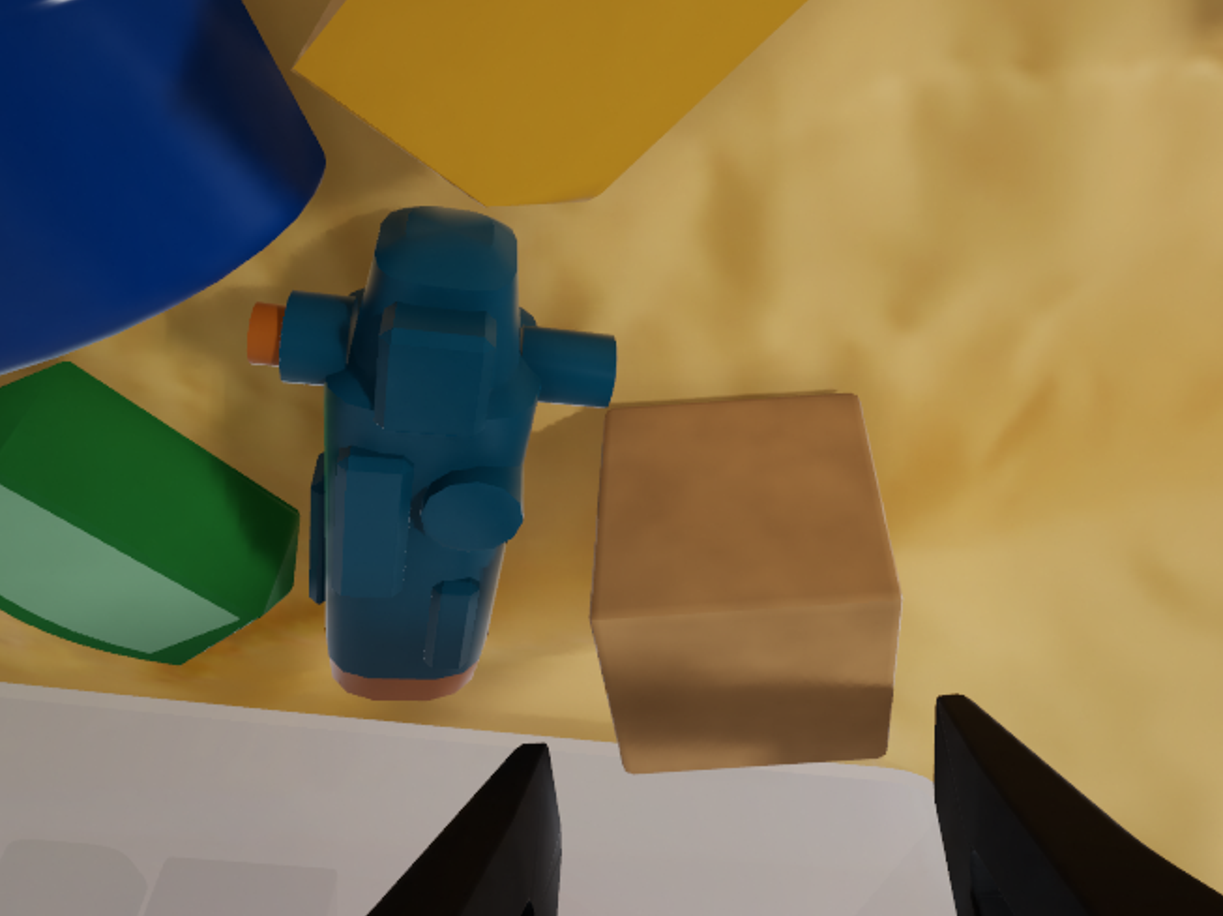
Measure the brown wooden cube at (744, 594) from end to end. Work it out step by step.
Real span ~ 4.0 cm
Edges: (732, 401), (755, 765)
Apparent span = sqrt((755 - 732)**2 + (765 - 401)**2) = 365 px
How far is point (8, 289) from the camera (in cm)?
8.1
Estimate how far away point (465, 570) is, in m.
0.107
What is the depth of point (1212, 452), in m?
0.127
